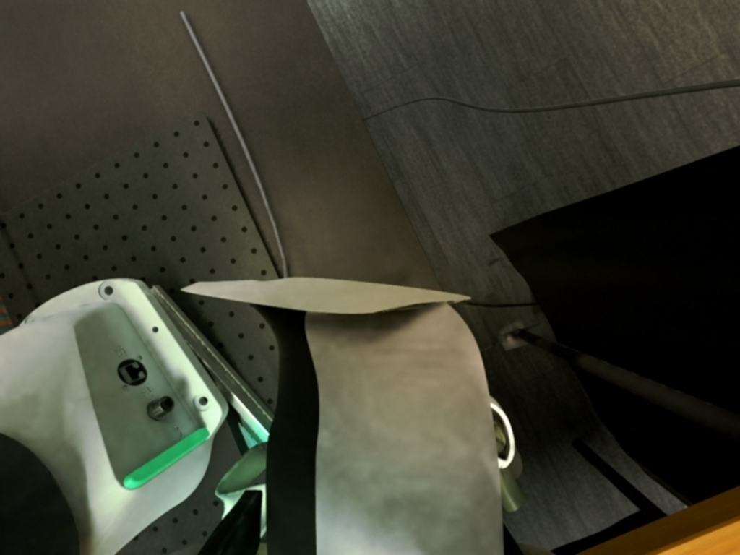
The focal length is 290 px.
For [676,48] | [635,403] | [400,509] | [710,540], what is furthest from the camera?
[676,48]

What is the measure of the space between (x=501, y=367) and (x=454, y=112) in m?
1.013

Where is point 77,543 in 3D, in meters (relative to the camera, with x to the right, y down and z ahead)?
(-0.166, 0.151, 0.164)

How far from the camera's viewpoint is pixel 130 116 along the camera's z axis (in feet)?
1.085

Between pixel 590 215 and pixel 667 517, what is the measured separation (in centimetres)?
47.4

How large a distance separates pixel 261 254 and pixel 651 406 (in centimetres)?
102.7

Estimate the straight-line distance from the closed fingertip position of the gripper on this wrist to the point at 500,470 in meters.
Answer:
0.213

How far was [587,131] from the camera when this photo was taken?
1097 millimetres

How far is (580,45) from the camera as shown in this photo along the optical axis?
3.604ft

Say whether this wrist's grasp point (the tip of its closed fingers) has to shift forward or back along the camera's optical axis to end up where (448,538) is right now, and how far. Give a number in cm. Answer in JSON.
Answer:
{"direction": "back", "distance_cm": 4.9}

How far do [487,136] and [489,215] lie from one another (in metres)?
0.309

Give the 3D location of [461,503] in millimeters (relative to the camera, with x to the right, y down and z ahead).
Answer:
(26, 65, 83)

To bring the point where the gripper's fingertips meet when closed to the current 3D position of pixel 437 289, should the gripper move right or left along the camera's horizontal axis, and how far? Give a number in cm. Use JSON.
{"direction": "right", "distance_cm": 7.4}

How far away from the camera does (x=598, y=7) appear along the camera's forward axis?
1.093m

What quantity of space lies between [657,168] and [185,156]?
1514mm

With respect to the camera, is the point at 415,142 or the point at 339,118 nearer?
the point at 339,118

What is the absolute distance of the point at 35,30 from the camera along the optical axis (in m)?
0.339

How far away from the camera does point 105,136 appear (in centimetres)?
33.3

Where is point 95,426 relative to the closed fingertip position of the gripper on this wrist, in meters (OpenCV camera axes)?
(-0.179, -0.001, 0.059)

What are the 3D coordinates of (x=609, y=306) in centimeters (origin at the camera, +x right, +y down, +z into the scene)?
(59.4, 7.1, 71.7)

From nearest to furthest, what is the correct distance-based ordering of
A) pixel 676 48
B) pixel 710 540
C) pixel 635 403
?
1. pixel 710 540
2. pixel 635 403
3. pixel 676 48

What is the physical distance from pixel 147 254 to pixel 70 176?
141mm

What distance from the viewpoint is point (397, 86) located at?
1.149 m

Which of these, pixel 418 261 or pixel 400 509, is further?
pixel 418 261

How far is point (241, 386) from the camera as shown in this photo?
0.298 metres

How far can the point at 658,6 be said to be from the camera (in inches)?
42.44

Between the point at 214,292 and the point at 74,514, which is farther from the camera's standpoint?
the point at 74,514
